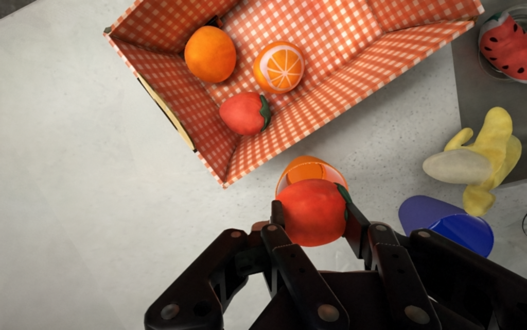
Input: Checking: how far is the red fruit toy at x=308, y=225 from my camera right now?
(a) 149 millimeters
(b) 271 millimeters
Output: a
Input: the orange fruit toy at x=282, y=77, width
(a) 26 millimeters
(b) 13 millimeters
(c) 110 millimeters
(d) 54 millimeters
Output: d
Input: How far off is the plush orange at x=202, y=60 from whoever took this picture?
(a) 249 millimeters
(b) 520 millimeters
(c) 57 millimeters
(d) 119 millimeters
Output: a
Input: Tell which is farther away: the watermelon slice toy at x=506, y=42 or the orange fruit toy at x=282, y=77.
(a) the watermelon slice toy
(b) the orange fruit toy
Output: a
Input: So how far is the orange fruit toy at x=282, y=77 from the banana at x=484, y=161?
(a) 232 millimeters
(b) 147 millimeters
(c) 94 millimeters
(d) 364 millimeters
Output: a
